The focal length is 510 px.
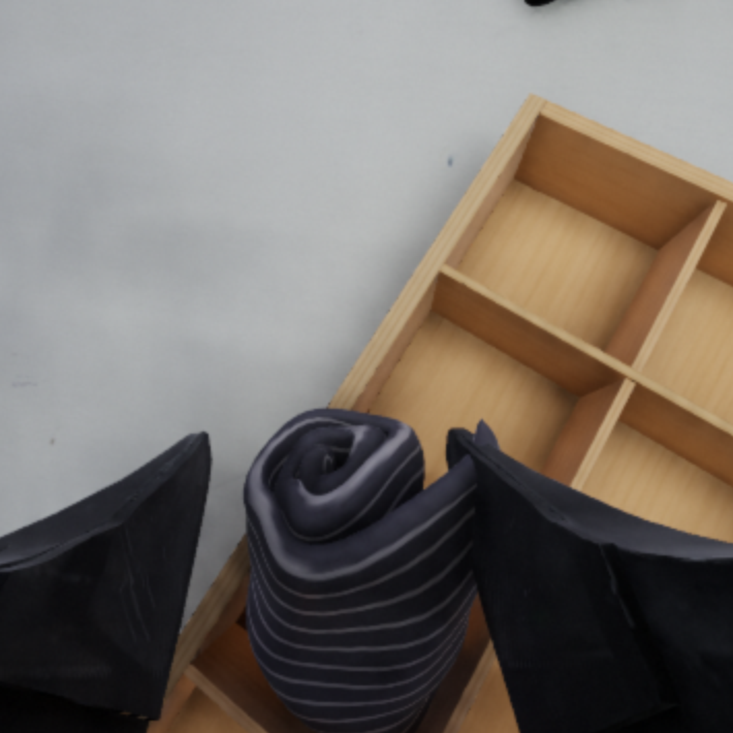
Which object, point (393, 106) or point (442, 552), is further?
point (393, 106)

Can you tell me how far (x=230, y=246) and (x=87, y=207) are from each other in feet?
0.26

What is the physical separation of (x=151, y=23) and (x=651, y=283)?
289 mm

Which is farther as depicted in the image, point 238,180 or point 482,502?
point 238,180

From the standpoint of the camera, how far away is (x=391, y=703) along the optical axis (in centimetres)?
15.8

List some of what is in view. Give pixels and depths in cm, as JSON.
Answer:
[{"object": "striped rolled cloth", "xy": [387, 632], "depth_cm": 13.8}]

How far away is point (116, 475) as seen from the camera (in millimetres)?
222

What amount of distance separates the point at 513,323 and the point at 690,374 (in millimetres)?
85

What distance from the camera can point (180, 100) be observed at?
0.25 m

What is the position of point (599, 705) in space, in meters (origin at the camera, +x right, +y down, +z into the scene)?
(0.032, 0.046, 0.082)

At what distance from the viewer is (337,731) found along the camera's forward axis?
0.550ft

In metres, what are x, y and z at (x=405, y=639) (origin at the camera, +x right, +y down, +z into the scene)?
(0.009, 0.065, 0.139)

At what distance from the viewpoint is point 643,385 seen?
6.81 inches

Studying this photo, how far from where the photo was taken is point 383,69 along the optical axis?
0.25 metres

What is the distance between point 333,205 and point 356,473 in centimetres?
15.2

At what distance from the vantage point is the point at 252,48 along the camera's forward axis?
0.26 m

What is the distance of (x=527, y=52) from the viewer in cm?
25.0
